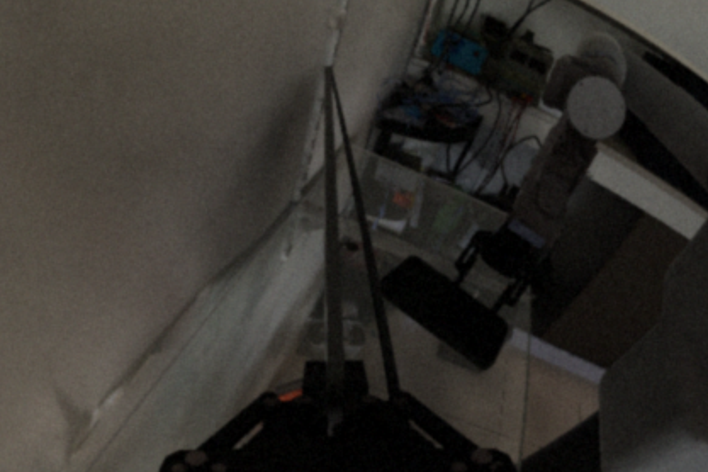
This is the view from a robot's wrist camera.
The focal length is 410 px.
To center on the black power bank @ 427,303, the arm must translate right.
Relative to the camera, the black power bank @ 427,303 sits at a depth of 17.6 inches.
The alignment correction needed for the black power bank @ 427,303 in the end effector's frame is 4.5 inches right and 3.8 inches down.
